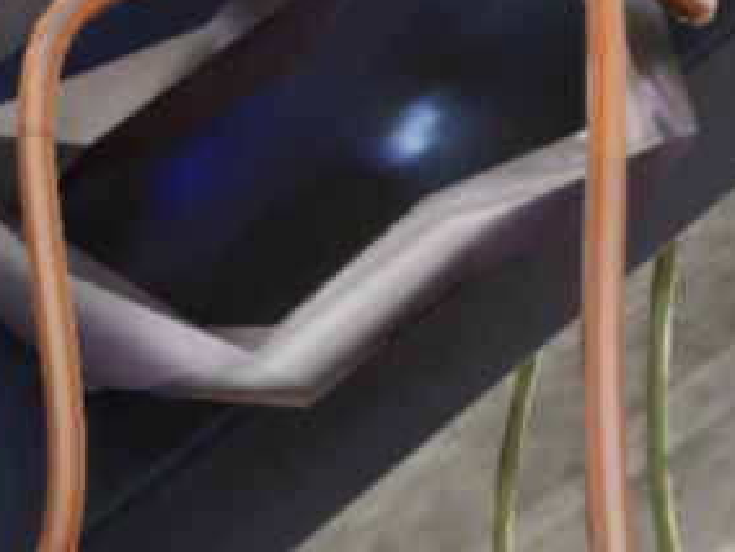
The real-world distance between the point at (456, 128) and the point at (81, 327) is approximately sixty-nine millimetres.
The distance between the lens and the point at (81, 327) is three hundred thirty millimetres.
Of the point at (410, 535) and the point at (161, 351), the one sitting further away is the point at (410, 535).
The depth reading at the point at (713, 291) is one thousand five hundred fifty-six millimetres.
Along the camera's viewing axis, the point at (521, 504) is one thousand four hundred seventy-seven millimetres out.
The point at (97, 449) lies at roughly three hundred forty-nine millimetres from the camera.
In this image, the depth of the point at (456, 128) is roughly three hundred seventy-nine millimetres.
